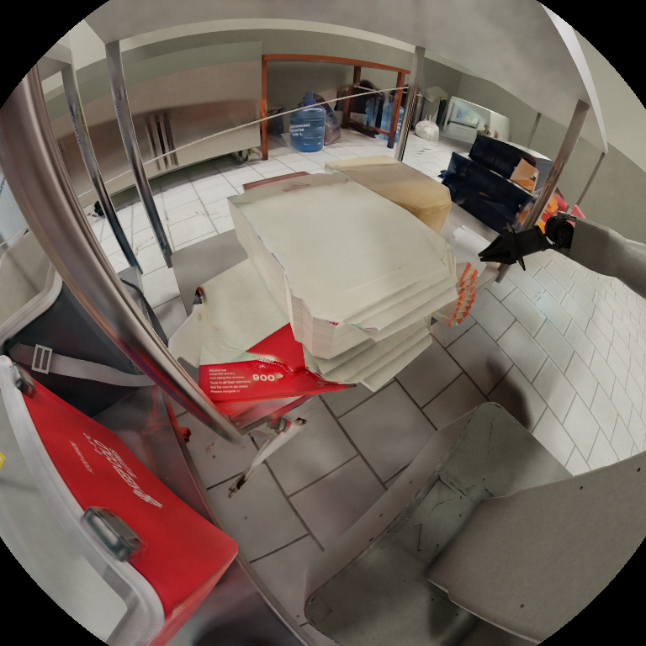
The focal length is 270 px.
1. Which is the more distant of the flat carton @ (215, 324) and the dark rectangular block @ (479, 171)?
The dark rectangular block.
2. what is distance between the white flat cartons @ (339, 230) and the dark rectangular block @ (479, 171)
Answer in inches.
34.2 in.
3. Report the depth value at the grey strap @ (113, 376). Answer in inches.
14.6 in.
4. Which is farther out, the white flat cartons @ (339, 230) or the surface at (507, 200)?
The surface at (507, 200).
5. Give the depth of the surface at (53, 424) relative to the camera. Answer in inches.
7.1 in.
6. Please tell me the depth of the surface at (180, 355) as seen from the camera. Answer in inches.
15.5 in.
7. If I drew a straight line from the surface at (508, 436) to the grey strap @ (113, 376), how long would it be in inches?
28.7 in.
